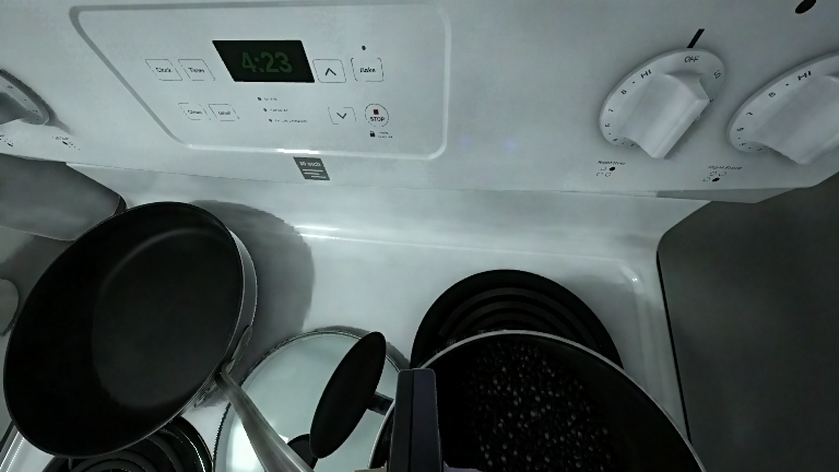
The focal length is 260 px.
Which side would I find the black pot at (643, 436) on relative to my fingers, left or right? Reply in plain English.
For alignment with the black pot at (643, 436), the direction of travel is right.
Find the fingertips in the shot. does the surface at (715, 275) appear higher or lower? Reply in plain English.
In the shot, the surface at (715, 275) appears higher than the fingertips.
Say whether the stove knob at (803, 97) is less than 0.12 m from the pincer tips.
no
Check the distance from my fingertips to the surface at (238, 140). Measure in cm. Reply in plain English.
Straight-line range from the fingertips to the surface at (238, 140): 23.8 cm.
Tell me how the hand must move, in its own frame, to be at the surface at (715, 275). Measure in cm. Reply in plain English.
The TCP reaches the surface at (715, 275) after a tool-frame translation of 35.0 cm to the right, 5.4 cm down and 21.9 cm forward.
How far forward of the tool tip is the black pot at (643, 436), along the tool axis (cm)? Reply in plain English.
Looking down the gripper's axis, the fingertips are behind the black pot at (643, 436) by 9.4 cm.
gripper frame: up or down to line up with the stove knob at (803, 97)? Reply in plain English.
To aim directly at the stove knob at (803, 97), the end effector must shift, in its own frame, up.
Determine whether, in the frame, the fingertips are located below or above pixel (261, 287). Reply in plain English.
The fingertips appear below pixel (261, 287) in the frame.
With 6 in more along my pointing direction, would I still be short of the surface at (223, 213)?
yes
